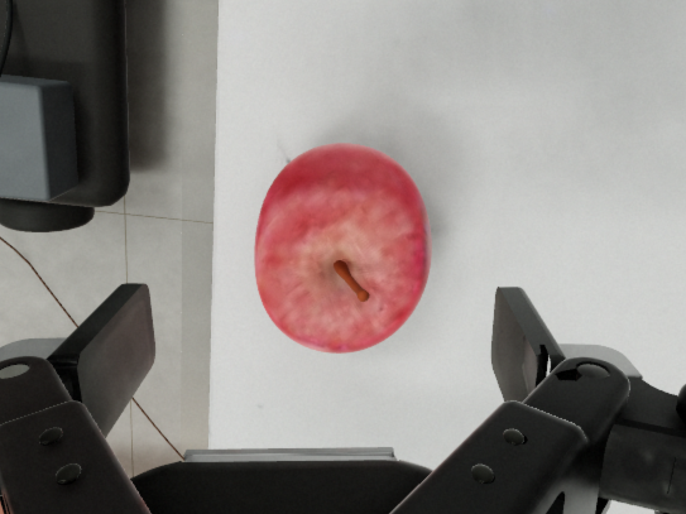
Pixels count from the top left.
Question: camera distance: the spot at pixel x=316, y=49 less than the red apple at x=355, y=217? Yes or no?
Answer: no

Question: The spot at pixel x=364, y=418 — depth? Tell me briefly.
Answer: 0.289 meters from the camera.

Question: How far does the camera sit from the spot at pixel x=370, y=57? Tell me briefly.
Answer: Roughly 0.229 meters.

Question: How far is the spot at pixel x=575, y=179 from me, looking through this camera? Tell me briefly.
Answer: Depth: 0.244 meters.

Question: Which one is more in the foreground, the spot at pixel x=193, y=411 or the spot at pixel x=466, y=291? Answer in a sentence.
Answer: The nearer one is the spot at pixel x=466, y=291.

Question: How far away from the viewer does the spot at pixel x=105, y=150 sit? Answer in a sentence.
Answer: Its depth is about 0.664 meters.

Question: What's the distance between the red apple at x=355, y=217 and the spot at pixel x=316, y=49? Answer in a sentence.
Answer: I get 0.084 meters.

